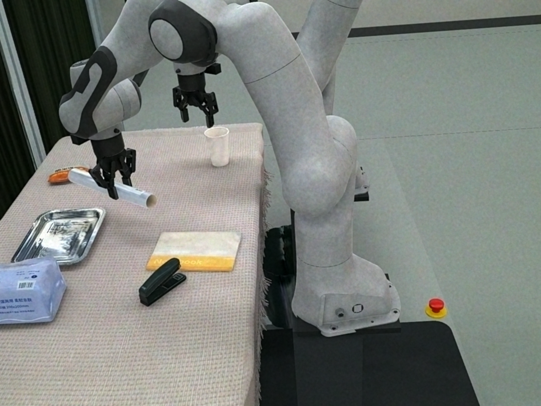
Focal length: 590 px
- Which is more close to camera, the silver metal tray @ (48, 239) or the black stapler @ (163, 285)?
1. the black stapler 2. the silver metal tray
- 1.
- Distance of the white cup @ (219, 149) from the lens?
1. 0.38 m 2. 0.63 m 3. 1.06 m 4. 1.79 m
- 4.
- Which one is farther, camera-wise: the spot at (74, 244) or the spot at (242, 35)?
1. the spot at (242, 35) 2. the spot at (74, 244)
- 2.
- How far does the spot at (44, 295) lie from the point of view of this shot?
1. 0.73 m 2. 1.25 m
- 2.
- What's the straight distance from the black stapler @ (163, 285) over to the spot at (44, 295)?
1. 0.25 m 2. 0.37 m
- 1.
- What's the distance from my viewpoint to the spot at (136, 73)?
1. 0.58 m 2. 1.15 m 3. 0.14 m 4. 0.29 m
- 2.
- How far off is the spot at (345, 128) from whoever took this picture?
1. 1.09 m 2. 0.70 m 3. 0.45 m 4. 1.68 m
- 1.
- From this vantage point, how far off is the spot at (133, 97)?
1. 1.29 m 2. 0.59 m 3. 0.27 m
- 1.
